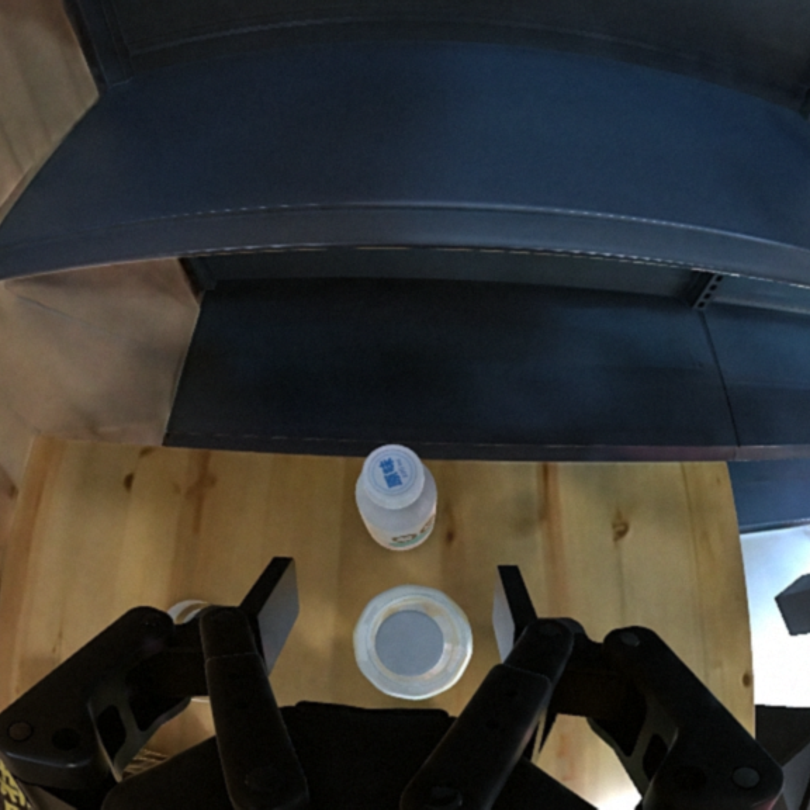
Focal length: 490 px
How far must the fingertips go to be at the point at (501,113)? Reply in plain English.
Answer: approx 37.3 centimetres
Suppose you drive the end effector forward by 10 centimetres. Would you still come up short of the point at (605,177)? (yes/no)
Answer: Yes
What is the up/down distance the TCP must travel in the tool frame to align with the point at (605,177)? Reply in plain English.
Answer: Nudge it 20.2 centimetres up.
